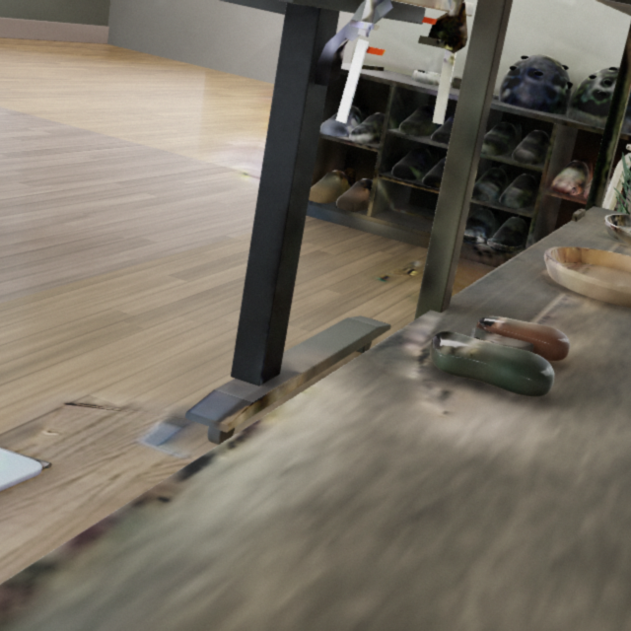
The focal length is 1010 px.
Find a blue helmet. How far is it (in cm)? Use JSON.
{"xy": [521, 81], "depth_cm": 295.4}
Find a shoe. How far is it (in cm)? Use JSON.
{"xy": [526, 191], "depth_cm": 301.2}
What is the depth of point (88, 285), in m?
2.12
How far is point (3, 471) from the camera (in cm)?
131.9
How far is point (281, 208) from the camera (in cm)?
152.0
